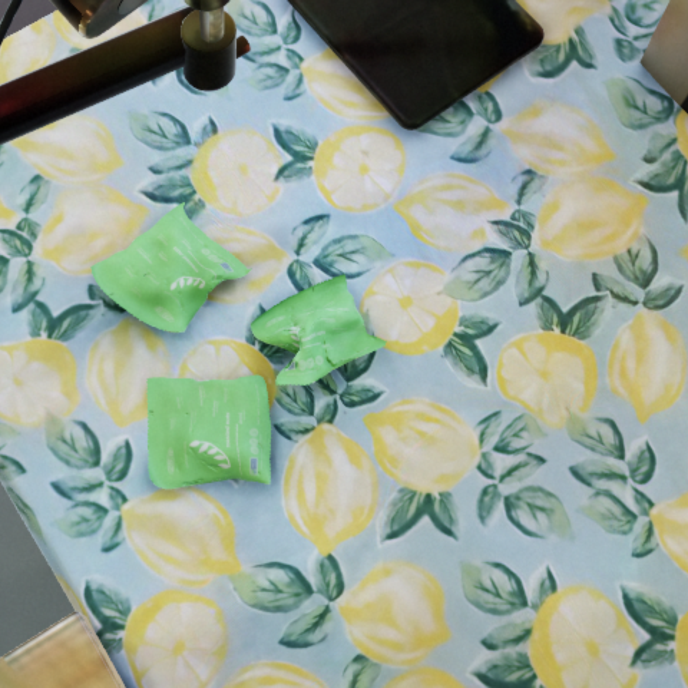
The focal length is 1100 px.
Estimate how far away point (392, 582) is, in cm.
77.7
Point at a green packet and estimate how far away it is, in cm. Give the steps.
Position in the image: (199, 427)
Opposite edges: (147, 433), (270, 430)
Span in the image = √((270 - 147)² + (433 - 430)²) = 123 px
True span ≈ 9.2 cm
Distance = focal length × true span / span in the image = 1100 × 9.2 / 123 = 82.3 cm
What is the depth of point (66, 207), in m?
0.89
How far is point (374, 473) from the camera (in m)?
0.80
